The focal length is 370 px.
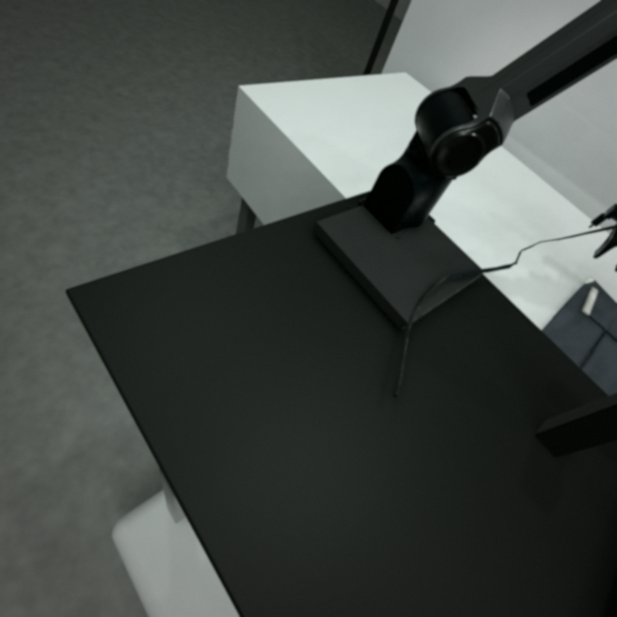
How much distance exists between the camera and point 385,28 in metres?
1.354

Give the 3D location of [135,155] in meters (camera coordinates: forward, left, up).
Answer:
(1.718, 0.796, 0.707)

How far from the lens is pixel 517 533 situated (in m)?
0.342

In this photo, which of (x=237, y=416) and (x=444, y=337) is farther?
(x=444, y=337)

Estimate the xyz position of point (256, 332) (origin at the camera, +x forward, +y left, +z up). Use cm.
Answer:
(38.3, 5.3, -2.5)

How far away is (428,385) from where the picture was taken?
1.331 feet

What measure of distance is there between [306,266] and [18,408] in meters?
1.044

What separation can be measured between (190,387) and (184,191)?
153.9cm

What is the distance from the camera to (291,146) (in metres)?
0.813

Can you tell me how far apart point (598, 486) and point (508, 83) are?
0.433 m

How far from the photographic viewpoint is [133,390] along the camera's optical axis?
318mm

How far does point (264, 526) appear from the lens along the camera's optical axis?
0.289 meters

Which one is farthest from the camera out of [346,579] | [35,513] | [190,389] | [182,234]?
[182,234]

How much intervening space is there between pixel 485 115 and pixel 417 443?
340 mm

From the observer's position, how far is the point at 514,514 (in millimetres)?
352

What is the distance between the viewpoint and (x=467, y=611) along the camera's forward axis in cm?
29.6

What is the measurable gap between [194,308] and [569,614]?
0.430m

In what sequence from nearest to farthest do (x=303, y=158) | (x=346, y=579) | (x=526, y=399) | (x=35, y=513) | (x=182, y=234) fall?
(x=346, y=579)
(x=526, y=399)
(x=303, y=158)
(x=35, y=513)
(x=182, y=234)

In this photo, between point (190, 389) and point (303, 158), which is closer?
point (190, 389)

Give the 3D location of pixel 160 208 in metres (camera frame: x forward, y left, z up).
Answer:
(1.581, 0.627, 0.423)

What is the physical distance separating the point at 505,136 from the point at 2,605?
1291 millimetres

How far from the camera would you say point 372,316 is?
0.438m
